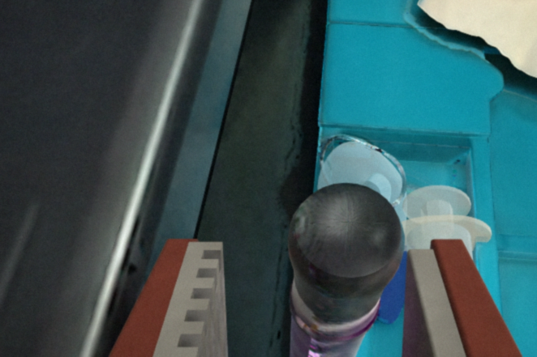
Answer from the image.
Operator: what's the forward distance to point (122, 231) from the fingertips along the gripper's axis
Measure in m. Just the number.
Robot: 0.007
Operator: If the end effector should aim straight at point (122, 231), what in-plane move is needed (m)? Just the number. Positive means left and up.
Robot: [+0.025, +0.007]
